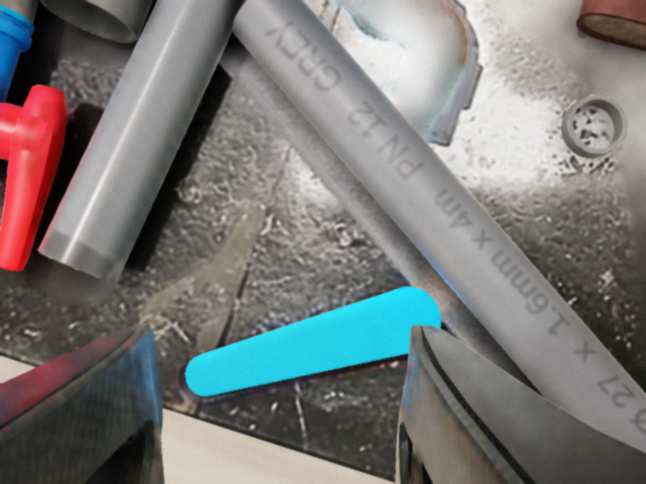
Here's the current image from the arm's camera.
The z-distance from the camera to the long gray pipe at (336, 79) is 8.6 inches.
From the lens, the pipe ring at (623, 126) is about 9.3 inches away.
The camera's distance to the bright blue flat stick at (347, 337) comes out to 9.1 inches.
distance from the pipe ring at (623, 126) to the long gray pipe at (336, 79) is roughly 4.2 inches
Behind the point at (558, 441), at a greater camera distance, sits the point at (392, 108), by 6.9 inches.
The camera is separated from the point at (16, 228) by 8.7 inches.
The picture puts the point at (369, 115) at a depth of 8.5 inches.
